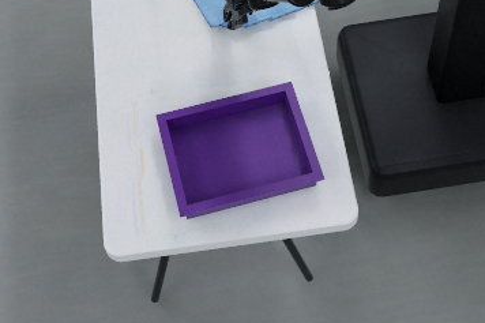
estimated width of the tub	34 cm.
